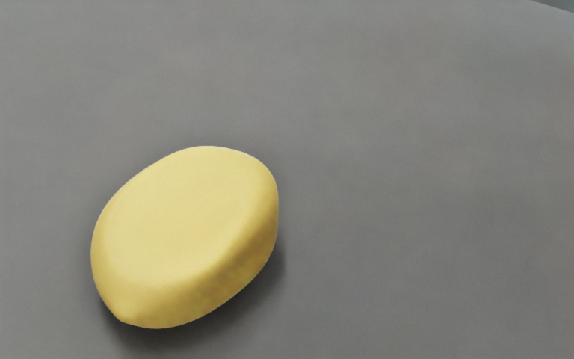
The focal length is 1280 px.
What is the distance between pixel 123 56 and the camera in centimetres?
53.0

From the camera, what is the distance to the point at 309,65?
56.1 cm

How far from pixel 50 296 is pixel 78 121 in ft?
0.270

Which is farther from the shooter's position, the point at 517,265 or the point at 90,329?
the point at 517,265

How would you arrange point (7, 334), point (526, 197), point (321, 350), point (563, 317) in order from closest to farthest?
point (7, 334), point (321, 350), point (563, 317), point (526, 197)

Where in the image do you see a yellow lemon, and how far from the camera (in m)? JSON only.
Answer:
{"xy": [140, 274], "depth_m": 0.428}

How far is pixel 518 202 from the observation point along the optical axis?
550mm

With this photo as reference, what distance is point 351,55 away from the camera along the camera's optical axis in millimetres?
573

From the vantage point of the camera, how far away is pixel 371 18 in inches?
23.34

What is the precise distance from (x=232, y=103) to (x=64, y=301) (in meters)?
0.124

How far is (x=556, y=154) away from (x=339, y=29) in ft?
0.371

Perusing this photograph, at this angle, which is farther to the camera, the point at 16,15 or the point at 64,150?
the point at 16,15

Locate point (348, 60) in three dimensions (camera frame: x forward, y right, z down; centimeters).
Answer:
(57.1, 2.8, -5.3)

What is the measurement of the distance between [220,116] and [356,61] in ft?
0.258

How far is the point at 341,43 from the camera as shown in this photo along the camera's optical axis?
57.6cm

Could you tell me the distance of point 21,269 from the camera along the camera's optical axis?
0.453m

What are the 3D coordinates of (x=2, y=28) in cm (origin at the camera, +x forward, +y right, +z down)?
(51.9, -11.6, -6.1)

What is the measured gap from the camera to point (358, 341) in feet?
1.573
